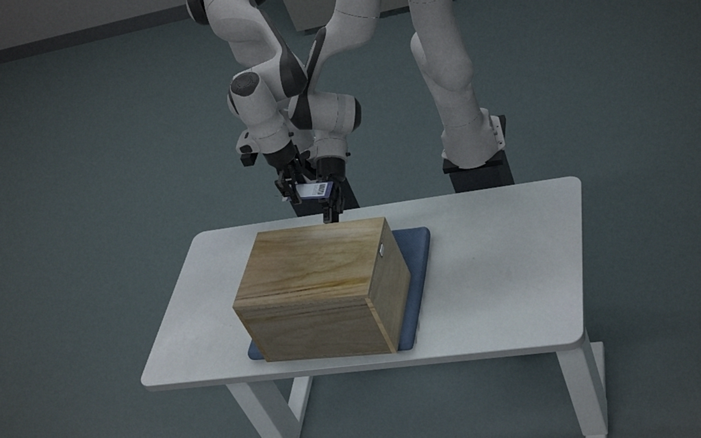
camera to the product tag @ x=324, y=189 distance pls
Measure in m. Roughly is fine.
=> Approx. 2.4 m.
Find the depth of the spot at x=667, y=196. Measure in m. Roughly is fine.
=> Approx. 3.5 m.
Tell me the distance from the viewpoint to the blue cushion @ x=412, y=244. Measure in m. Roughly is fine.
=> Approx. 2.6 m.
